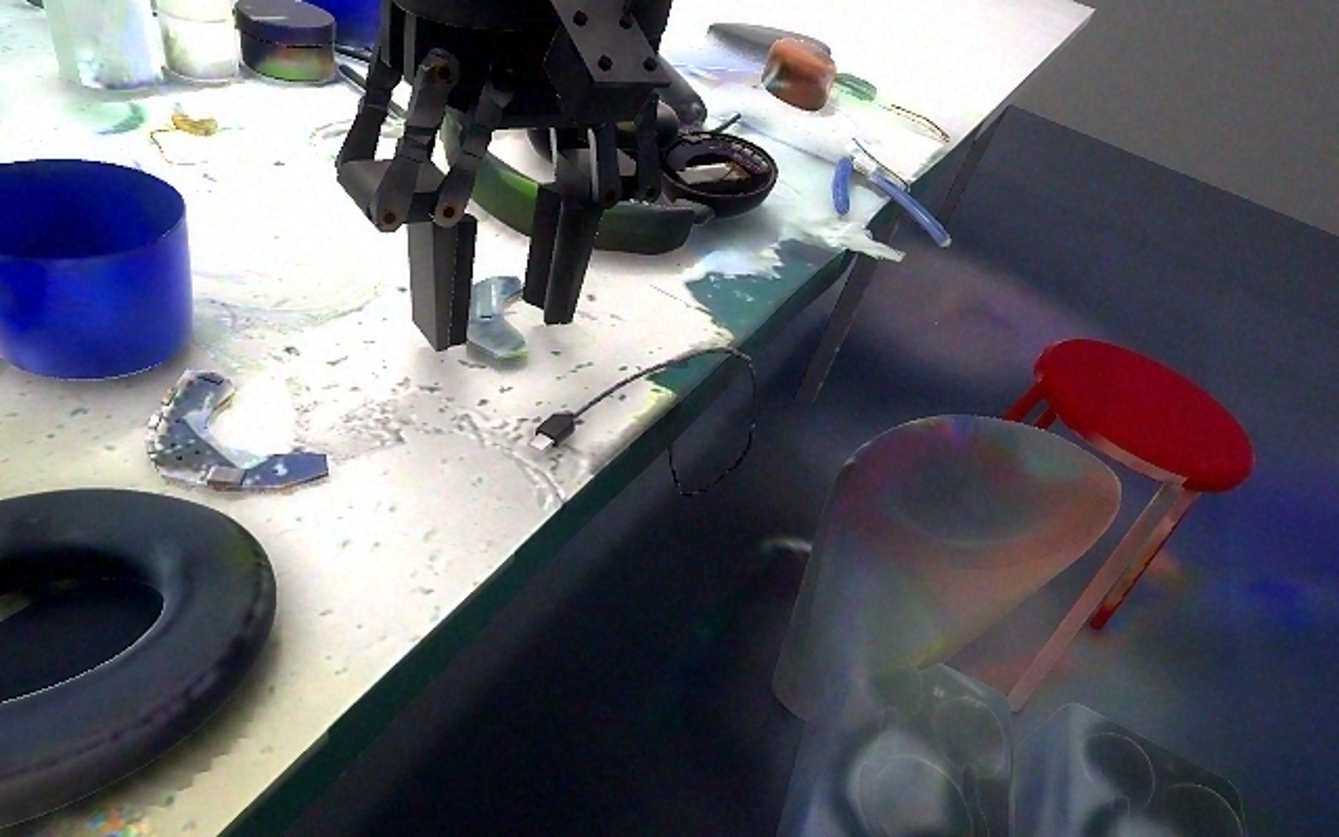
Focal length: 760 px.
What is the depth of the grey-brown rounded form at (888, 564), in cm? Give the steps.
Real span ≈ 44.9 cm
Edges: (782, 647), (1055, 435)
Apparent span = √((1055 − 782)² + (647 − 435)²) = 346 px
Distance from the camera = focal length × real span ÷ apparent span = 760 × 44.9 ÷ 346 = 98.6 cm
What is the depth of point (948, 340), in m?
2.04
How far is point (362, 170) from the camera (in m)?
0.24
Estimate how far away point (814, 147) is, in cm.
62.2
